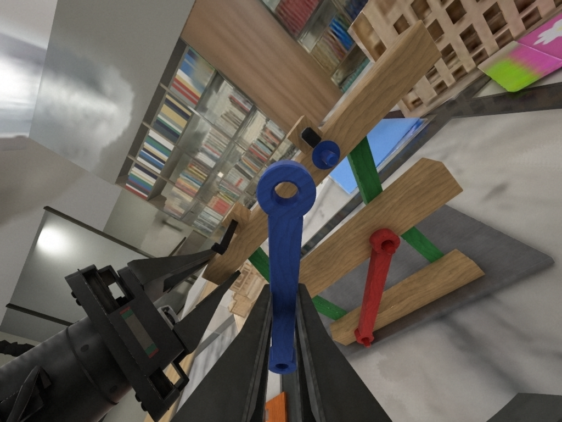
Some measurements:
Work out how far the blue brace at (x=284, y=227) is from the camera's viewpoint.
around 6.7 cm
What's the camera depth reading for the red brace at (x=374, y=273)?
around 16.1 cm
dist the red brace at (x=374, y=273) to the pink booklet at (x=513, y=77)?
around 42.1 cm
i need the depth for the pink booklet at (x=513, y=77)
around 27.6 cm
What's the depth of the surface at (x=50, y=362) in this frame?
around 8.6 cm
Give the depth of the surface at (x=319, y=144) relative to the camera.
around 11.6 cm
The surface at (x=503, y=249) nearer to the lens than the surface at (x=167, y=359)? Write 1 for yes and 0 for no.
0
